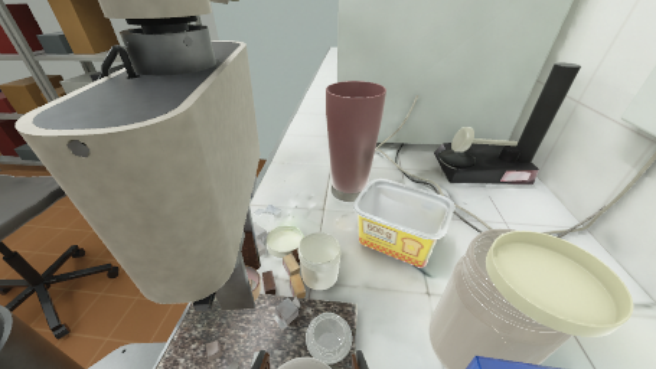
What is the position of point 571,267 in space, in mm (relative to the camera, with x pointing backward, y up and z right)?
(-221, -66, 191)

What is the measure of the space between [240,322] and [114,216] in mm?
279

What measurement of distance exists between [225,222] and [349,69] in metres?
0.558

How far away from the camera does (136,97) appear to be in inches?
3.60

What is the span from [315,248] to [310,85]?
936 mm

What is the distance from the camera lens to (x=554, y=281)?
0.209 m

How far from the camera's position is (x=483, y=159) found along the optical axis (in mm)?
583

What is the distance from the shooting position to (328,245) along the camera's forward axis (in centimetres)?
38.1

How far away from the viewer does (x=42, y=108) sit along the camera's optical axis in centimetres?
8.2

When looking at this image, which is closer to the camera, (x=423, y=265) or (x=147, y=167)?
(x=147, y=167)

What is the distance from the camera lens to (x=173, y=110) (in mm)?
82

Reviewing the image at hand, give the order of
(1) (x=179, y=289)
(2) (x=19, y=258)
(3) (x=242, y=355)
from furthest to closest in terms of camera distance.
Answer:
(2) (x=19, y=258)
(3) (x=242, y=355)
(1) (x=179, y=289)

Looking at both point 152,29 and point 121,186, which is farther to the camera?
point 152,29

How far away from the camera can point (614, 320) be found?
0.607 ft

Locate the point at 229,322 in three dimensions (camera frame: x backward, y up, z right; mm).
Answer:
(-313, -165, -118)

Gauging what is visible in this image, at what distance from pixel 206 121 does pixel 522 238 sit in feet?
0.854

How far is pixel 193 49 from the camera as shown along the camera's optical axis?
11.6 centimetres
